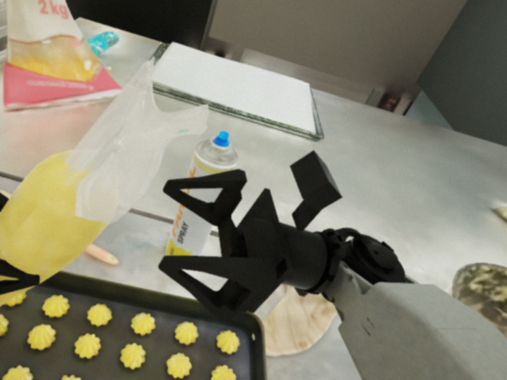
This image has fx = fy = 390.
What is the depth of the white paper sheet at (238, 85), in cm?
132.6
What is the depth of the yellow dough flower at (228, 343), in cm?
54.3
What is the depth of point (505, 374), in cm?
28.1
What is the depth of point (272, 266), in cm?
31.5
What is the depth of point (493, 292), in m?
0.580
